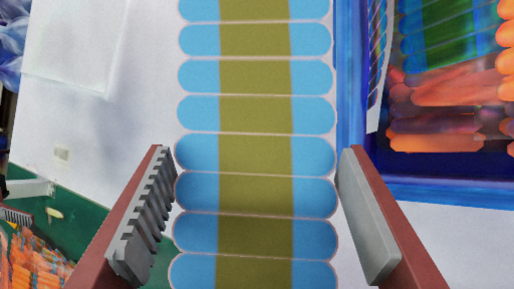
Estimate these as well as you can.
<question>Is the blue bin at [458, 198] left or right of the robot hand? Tell me briefly.</question>
<answer>Right for the blue bin at [458, 198].</answer>
<question>How far must the jaws travel forward to reach the level of the blue bin at [458, 198]? Measure in meters. Answer in a sentence.</question>
<answer>It's 0.023m.</answer>
